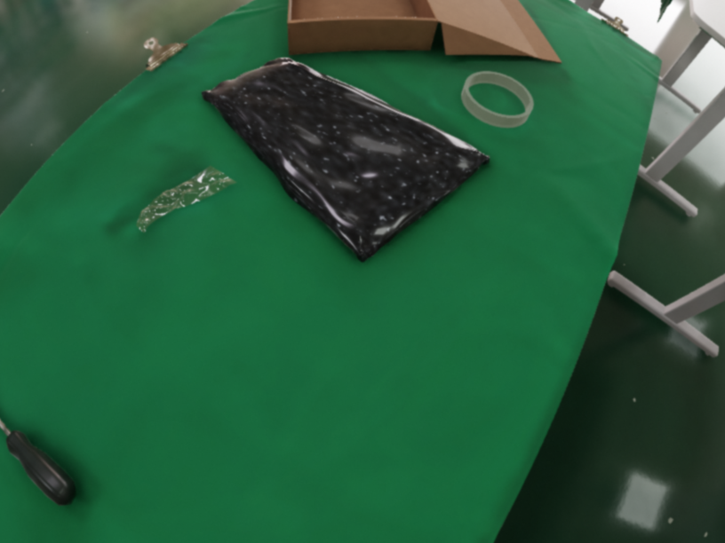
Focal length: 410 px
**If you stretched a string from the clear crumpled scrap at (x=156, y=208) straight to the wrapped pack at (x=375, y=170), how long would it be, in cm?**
21.3 cm

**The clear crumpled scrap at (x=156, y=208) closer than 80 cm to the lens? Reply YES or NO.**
YES

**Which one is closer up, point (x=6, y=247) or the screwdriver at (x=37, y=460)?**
the screwdriver at (x=37, y=460)

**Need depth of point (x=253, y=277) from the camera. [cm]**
33.7 cm

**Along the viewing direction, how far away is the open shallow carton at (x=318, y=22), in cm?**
42.0 cm

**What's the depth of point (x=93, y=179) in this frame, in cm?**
37.4 cm

